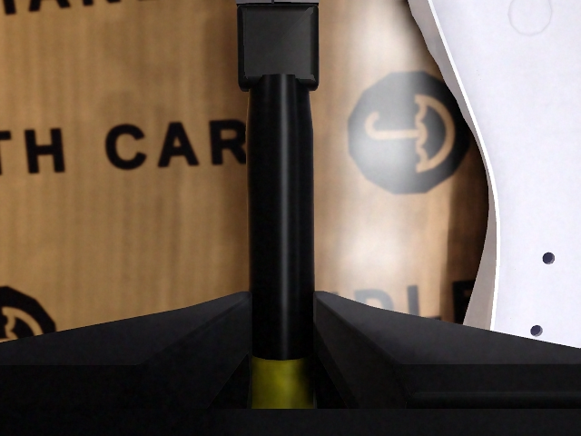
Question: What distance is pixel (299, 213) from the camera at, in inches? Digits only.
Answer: 4

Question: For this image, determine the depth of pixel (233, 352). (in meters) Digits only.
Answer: 0.09

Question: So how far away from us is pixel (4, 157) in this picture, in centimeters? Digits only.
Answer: 17

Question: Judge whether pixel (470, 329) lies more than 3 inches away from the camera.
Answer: no

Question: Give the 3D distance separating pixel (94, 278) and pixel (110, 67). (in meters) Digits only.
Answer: 0.06

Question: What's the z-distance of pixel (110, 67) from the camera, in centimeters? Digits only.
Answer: 16

